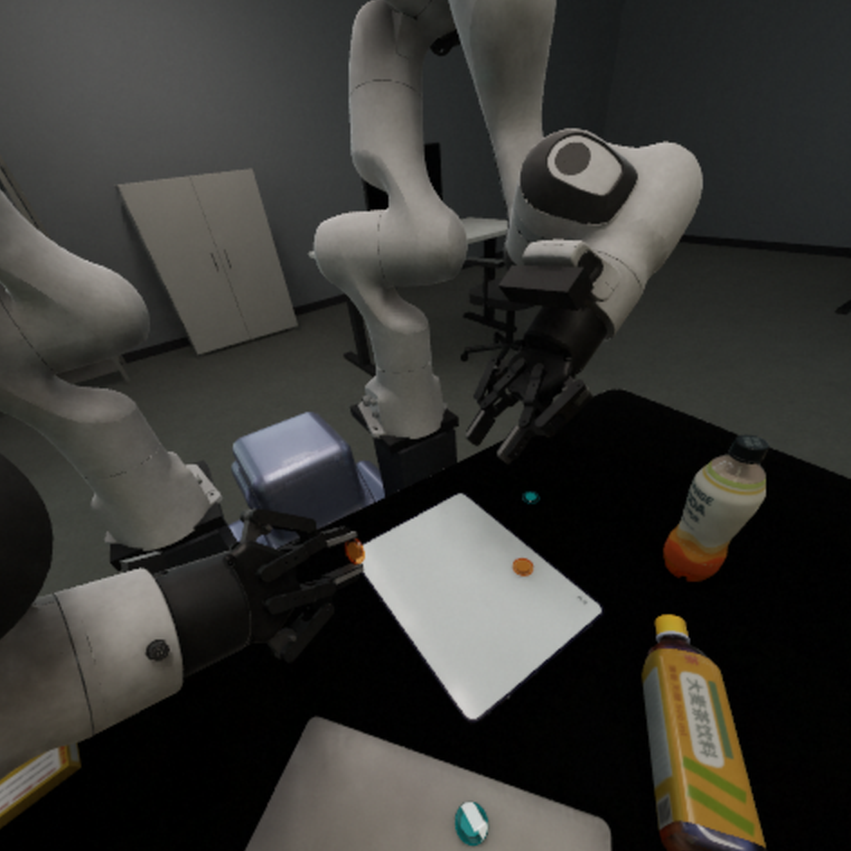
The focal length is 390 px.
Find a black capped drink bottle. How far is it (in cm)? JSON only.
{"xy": [707, 521], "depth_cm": 45.0}
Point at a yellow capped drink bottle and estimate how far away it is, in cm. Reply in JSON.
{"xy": [698, 810], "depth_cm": 30.5}
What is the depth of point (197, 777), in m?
0.41
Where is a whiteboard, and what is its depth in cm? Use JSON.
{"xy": [490, 635], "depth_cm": 48.8}
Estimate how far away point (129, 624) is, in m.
0.23
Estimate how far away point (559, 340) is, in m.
0.39
